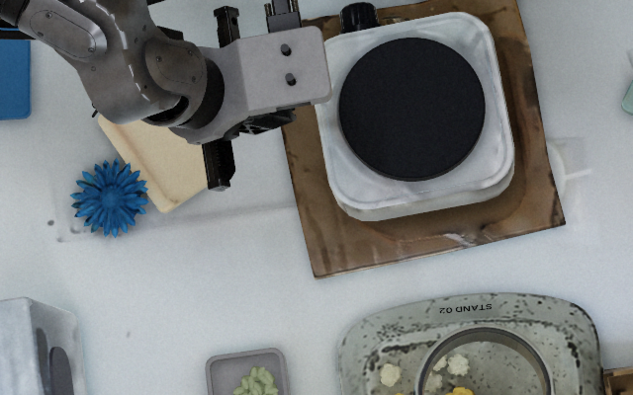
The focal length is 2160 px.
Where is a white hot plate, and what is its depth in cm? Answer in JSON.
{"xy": [443, 116], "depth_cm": 153.4}
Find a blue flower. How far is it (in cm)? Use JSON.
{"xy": [106, 202], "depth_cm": 158.5}
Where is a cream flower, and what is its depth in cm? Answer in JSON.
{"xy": [392, 375], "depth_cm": 153.1}
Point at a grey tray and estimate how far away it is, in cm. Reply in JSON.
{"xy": [233, 368], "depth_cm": 156.1}
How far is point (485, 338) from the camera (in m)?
1.367
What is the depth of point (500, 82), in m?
1.550
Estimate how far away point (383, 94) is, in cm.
154.1
